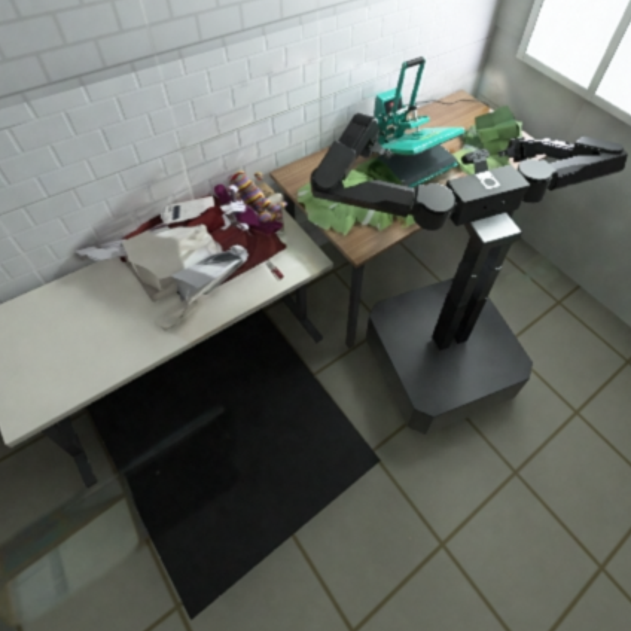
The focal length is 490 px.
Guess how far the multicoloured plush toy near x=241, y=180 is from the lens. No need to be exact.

2.0 meters

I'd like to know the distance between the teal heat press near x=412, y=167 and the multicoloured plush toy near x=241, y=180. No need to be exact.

0.7 meters

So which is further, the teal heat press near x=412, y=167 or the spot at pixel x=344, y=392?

the spot at pixel x=344, y=392

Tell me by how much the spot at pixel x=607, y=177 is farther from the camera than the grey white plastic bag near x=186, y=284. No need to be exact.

0.4 meters

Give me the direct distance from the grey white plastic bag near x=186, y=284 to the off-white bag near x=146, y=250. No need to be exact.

0.2 meters

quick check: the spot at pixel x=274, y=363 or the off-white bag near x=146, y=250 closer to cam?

the off-white bag near x=146, y=250

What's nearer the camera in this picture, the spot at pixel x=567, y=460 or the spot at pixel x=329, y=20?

the spot at pixel x=329, y=20

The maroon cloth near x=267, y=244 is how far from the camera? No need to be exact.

2.0 meters

